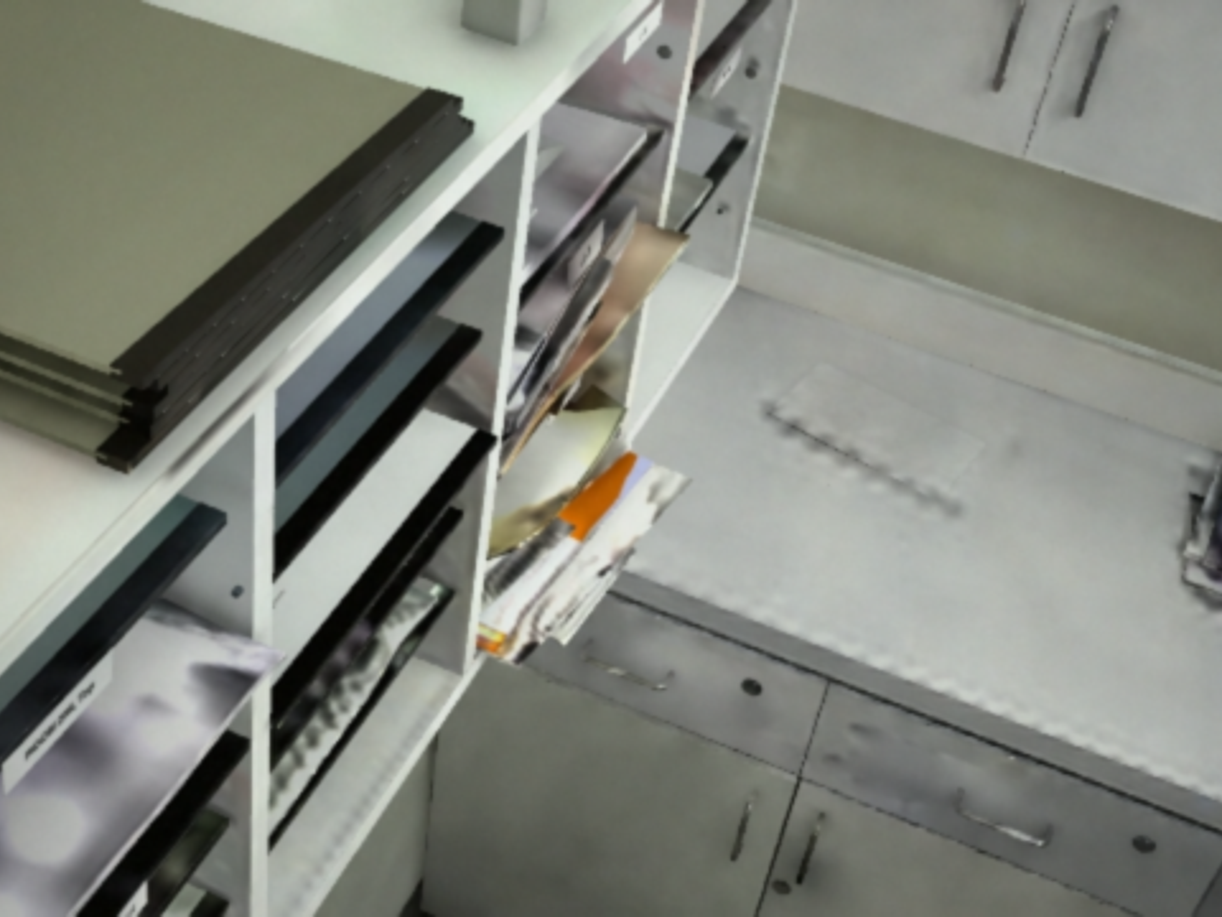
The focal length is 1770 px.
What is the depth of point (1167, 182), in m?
1.732
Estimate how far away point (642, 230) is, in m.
1.122
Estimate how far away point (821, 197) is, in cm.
228.0
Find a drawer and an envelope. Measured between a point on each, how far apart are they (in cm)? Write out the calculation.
Drawer: at (1047, 836), depth ≈ 190.2 cm
Envelope: at (594, 403), depth ≈ 121.1 cm
Offset in the image plane ≈ 65.8 cm
Depth offset = 190.2 - 121.1 = 69.1 cm
Distance = sqrt(offset in the image plane^2 + depth offset^2) = sqrt(65.8^2 + 69.1^2) = 95.4 cm
